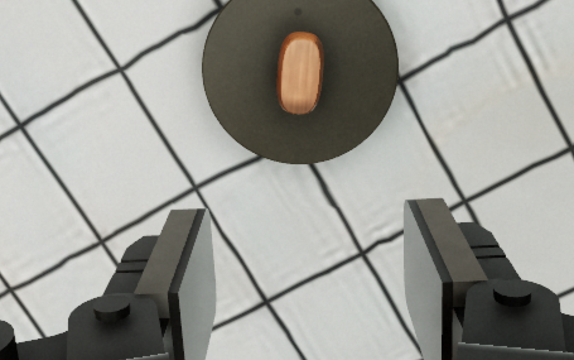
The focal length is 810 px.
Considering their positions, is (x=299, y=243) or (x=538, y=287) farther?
(x=299, y=243)

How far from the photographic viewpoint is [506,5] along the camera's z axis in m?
0.252

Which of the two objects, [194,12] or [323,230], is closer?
[194,12]

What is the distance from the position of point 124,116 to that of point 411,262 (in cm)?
14.4

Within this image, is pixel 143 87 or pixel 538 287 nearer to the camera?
pixel 538 287

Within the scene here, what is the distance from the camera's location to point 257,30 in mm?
242

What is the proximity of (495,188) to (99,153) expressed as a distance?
0.433 ft

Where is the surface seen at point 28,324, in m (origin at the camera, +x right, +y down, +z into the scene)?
(-0.092, 0.051, 0.288)

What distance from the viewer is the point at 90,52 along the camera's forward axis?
257mm

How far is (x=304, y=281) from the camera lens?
0.283m

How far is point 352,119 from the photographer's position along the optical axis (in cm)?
25.1

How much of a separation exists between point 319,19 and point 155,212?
0.087 metres

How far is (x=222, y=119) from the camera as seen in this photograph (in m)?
0.251

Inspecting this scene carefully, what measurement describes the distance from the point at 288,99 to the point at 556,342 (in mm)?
151

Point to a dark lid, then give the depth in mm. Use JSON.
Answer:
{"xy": [324, 84], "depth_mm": 246}

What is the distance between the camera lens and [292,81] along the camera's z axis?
0.239m

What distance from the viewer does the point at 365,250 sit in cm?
27.9

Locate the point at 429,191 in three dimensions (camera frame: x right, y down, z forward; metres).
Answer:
(0.047, 0.004, 0.272)
